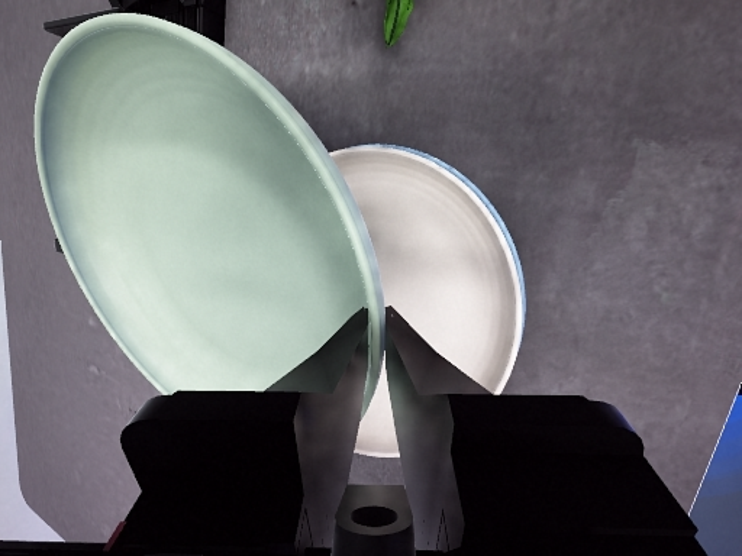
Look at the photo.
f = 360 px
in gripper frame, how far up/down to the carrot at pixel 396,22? 11.6 cm up
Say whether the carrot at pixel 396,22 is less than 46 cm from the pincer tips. yes
